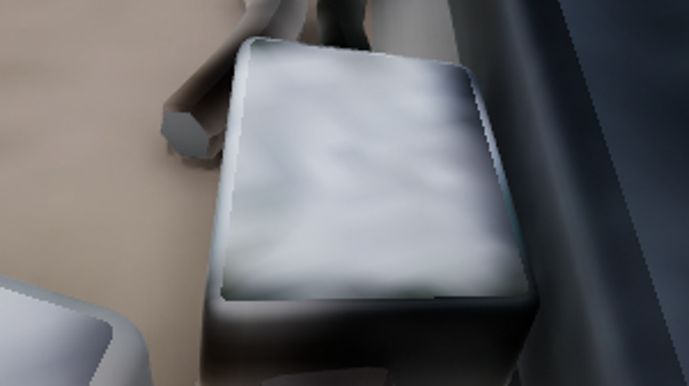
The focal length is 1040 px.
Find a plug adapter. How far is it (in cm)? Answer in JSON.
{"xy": [336, 212], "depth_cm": 13.3}
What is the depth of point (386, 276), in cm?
12.5
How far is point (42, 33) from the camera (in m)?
0.200
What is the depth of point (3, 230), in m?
0.161
